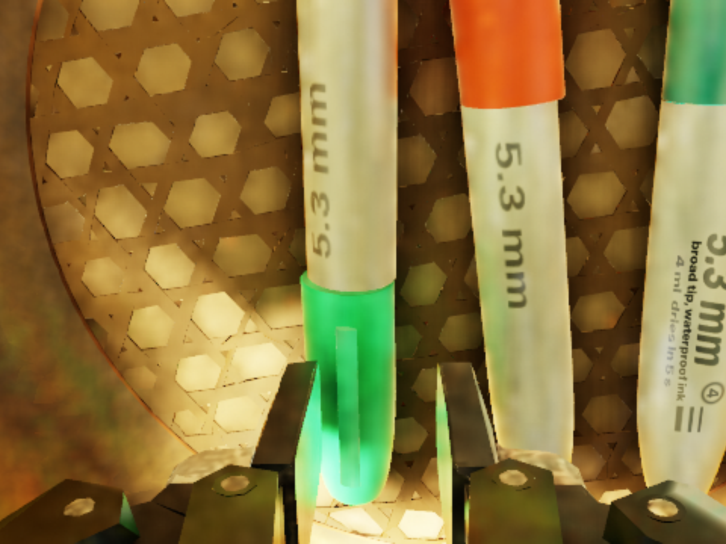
In the photo, the spot at (15, 95) is found to the left of the gripper.
The distance separating the spot at (427, 256) from the fingertips is three centimetres.
For the TCP to aim directly at the spot at (271, 85), the required in-plane correction is two centimetres to the left and six centimetres up.
In gripper coordinates, the vertical delta from the gripper's pointing axis to the spot at (15, 95) is six centimetres up.
